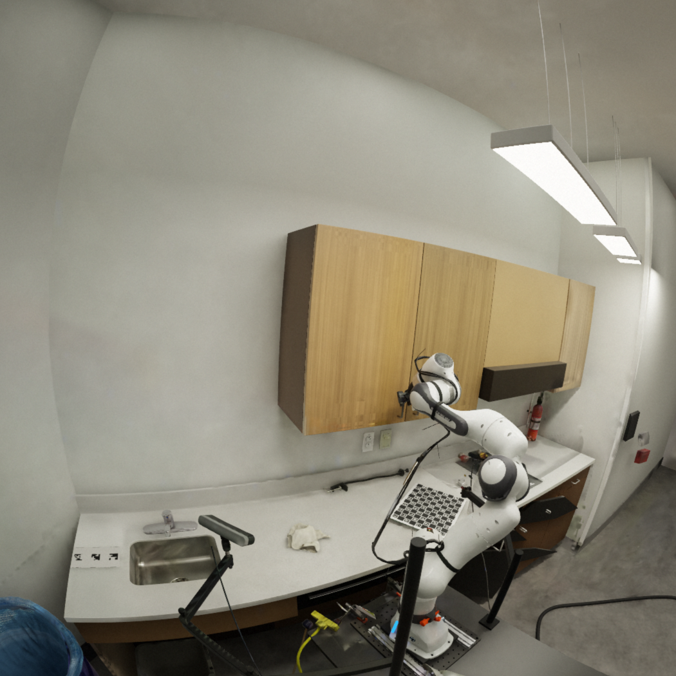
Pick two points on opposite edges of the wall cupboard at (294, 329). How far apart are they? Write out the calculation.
Actual size ≈ 75.4 cm
Edge pixels: (288, 417), (301, 229)
Size in the image = √((301 − 288)² + (417 − 229)²) = 188 px
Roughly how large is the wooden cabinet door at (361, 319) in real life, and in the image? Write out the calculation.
Actual size ≈ 75.8 cm
Edge pixels: (351, 429), (370, 232)
Size in the image = √((370 − 351)² + (429 − 232)²) = 198 px
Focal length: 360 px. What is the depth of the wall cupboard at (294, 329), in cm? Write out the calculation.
Distance = focal length × actual size ÷ size in the image = 360 × 75.4 ÷ 188 = 144.4 cm
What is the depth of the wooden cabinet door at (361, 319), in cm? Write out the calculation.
Distance = focal length × actual size ÷ size in the image = 360 × 75.8 ÷ 198 = 137.8 cm
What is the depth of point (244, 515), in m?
1.436
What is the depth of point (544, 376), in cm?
195.3
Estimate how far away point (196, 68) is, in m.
1.049
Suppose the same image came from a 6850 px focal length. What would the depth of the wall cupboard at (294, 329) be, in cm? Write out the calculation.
Distance = focal length × actual size ÷ size in the image = 6850 × 75.4 ÷ 188 = 2747.3 cm
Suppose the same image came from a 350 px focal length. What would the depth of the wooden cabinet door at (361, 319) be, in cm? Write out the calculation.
Distance = focal length × actual size ÷ size in the image = 350 × 75.8 ÷ 198 = 134.0 cm
